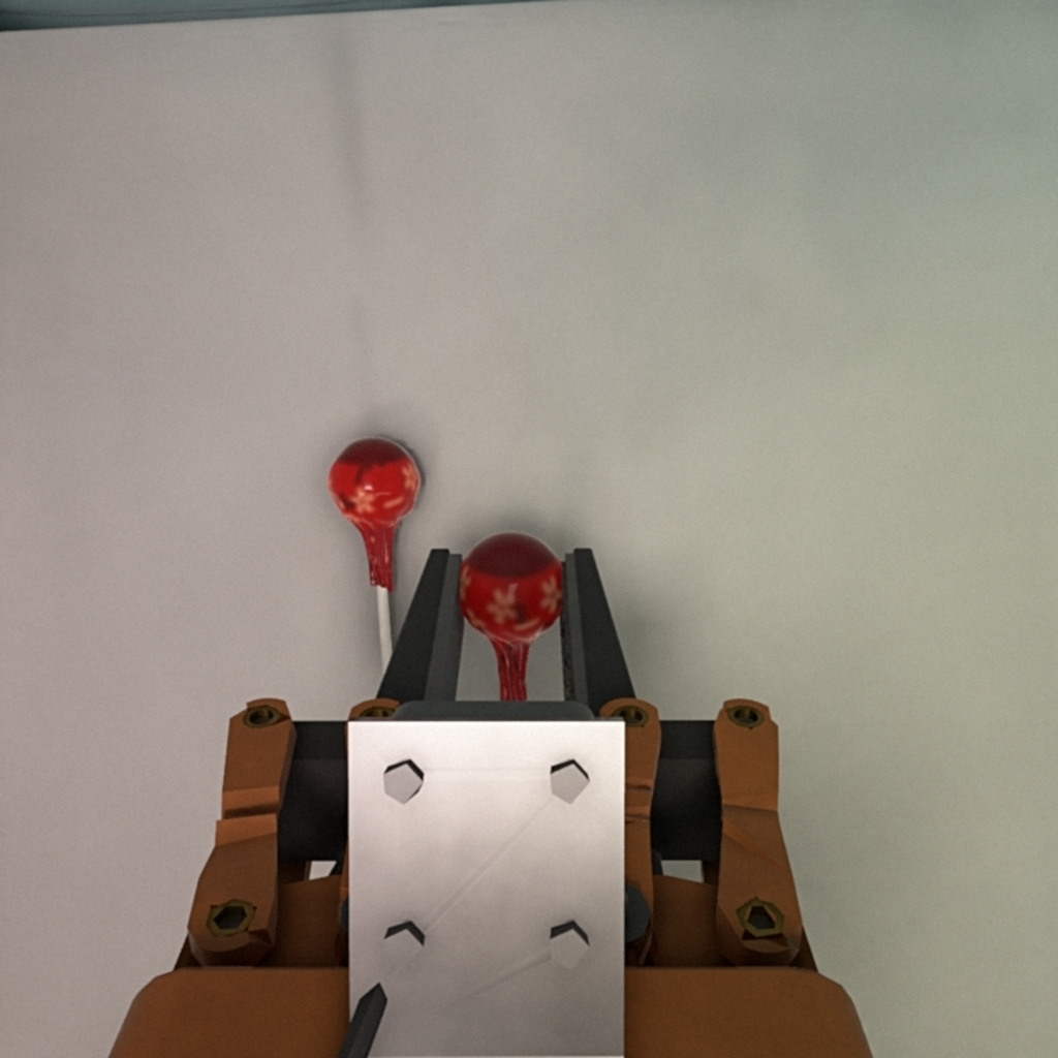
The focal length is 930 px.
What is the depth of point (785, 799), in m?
0.297
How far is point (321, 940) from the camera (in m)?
0.119
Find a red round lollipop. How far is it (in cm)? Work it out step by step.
Position in the image: (523, 597)
Edge pixels: (464, 615), (558, 615)
Size in the image = 558 − 464 = 94 px
Actual size ≈ 2.2 cm
Depth = focal length × actual size ÷ size in the image = 930 × 2.2 ÷ 94 = 21.8 cm
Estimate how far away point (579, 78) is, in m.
0.265
